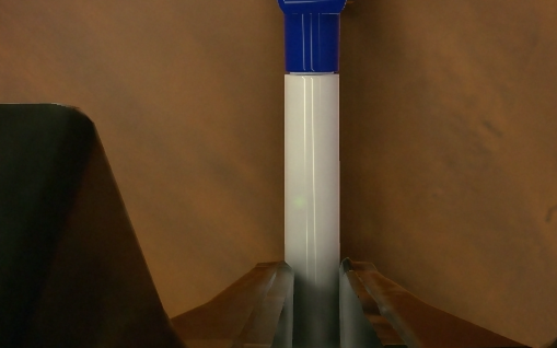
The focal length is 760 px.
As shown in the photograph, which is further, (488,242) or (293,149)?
(488,242)

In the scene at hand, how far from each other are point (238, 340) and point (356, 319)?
1.35 inches

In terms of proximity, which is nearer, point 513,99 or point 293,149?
point 293,149

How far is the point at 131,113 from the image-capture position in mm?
153

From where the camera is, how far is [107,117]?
0.504 feet

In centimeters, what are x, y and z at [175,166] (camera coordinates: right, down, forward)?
(-2.1, -0.1, 15.5)

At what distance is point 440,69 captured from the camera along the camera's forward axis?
5.71 inches

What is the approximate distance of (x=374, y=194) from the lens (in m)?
0.152

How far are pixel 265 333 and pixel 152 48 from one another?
0.086m

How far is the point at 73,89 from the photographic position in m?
0.153

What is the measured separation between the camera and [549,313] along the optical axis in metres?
0.155

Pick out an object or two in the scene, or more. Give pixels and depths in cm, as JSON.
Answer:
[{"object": "white marker", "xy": [322, 302], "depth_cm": 12.7}]

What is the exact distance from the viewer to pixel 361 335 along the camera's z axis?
96mm

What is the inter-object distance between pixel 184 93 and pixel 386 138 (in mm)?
41

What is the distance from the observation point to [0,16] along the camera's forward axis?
15.1 cm

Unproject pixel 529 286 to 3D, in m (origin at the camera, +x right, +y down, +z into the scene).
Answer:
(0.051, 0.023, 0.154)
